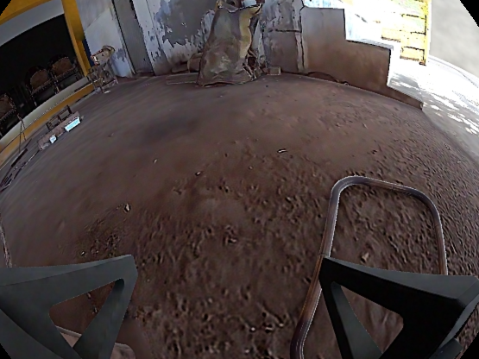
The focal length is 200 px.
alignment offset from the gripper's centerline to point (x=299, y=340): right 103 millimetres, down 219 millimetres
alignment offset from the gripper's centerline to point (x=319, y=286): right 146 millimetres, down 167 millimetres
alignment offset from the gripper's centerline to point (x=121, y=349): left 195 millimetres, down 268 millimetres
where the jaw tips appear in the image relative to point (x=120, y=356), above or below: above
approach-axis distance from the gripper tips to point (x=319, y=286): 159 millimetres
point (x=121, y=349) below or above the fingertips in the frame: below
